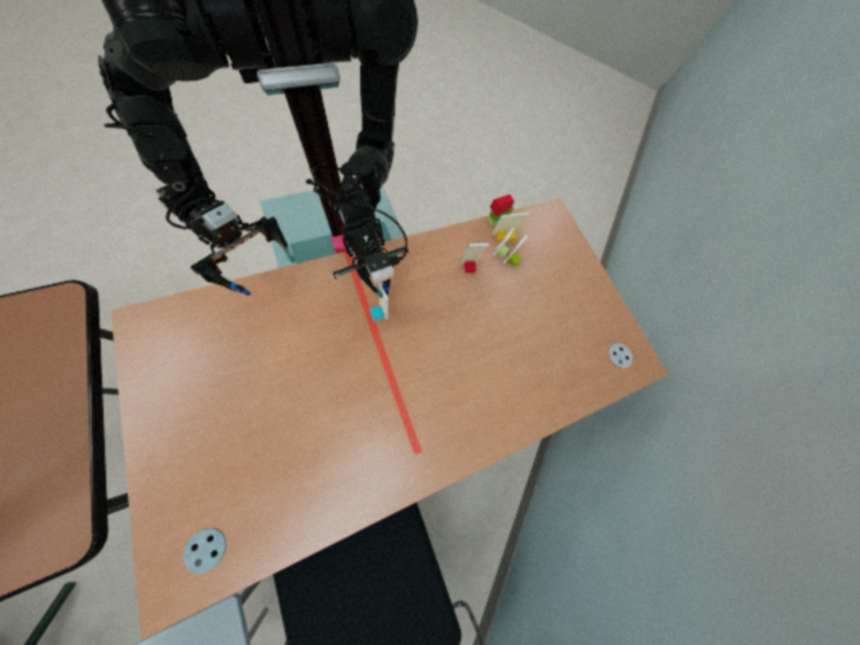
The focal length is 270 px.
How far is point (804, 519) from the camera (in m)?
0.52
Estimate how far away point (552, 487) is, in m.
1.21
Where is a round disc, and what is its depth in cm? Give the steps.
Pixel: (211, 546)
Opposite edges: (191, 537), (217, 563)
Size in the image = sqrt((217 - 191)^2 + (563 - 537)^2) = 37 px
Actual size ≈ 7.7 cm
Distance from the camera = focal length * actual size / size in the image = 270 * 7.7 / 37 = 56.2 cm
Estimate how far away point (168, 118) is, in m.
0.48
